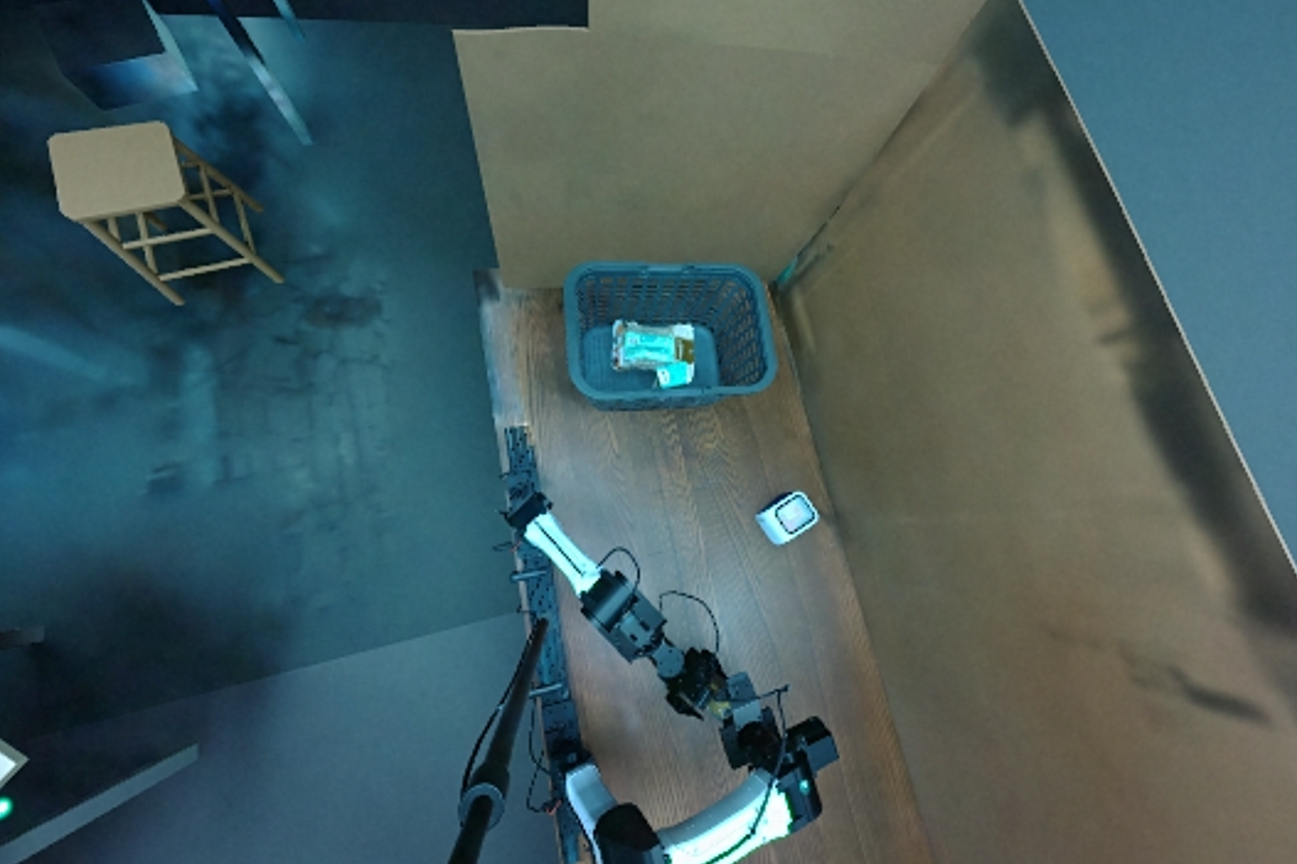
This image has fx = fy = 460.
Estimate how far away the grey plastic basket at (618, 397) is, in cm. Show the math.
Real size ~ 43.9 cm
Edge pixels: (566, 336), (772, 336)
Size in the image = 772 - 566 = 206 px
Distance = focal length * real size / size in the image = 460 * 43.9 / 206 = 98.0 cm
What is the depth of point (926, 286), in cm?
83.3
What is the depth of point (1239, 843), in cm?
53.5
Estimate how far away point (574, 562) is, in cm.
82.8
